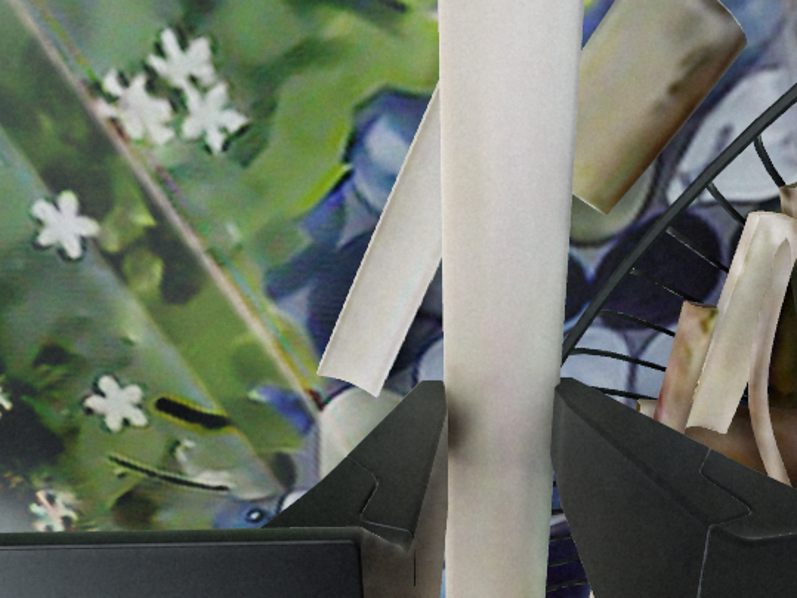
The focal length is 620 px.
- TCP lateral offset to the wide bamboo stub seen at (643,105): Right by 5 cm.
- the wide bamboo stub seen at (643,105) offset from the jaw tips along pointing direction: 9 cm.
